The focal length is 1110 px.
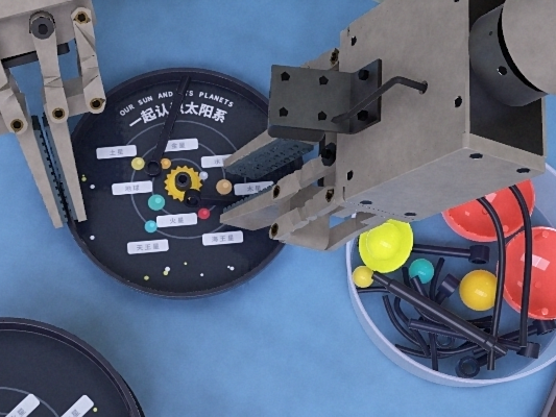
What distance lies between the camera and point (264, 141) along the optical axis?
0.543 meters

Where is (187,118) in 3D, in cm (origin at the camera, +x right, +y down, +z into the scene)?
(-4.9, -4.9, 60.0)

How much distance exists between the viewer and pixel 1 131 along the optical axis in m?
0.532

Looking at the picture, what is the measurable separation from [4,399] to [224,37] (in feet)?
0.802

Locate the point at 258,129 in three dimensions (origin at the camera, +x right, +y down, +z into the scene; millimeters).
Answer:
(-11, -42, 600)

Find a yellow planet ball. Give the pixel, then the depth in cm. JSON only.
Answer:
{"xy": [479, 293], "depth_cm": 55.7}

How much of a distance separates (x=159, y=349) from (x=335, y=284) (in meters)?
0.097

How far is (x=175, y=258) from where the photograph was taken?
0.575 metres

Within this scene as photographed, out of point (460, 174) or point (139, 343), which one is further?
point (139, 343)

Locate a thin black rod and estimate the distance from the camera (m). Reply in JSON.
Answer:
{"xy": [413, 330], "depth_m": 0.563}

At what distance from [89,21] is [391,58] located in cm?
15.1

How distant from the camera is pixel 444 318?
0.554 m

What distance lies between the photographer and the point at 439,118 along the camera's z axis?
1.350 feet

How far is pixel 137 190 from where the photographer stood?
586 millimetres

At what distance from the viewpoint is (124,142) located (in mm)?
594

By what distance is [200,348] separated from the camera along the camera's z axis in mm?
565

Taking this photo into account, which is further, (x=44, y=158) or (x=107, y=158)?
(x=107, y=158)

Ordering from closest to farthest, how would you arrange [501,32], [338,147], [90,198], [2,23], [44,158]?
[501,32]
[338,147]
[2,23]
[44,158]
[90,198]

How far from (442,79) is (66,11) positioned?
19.1 cm
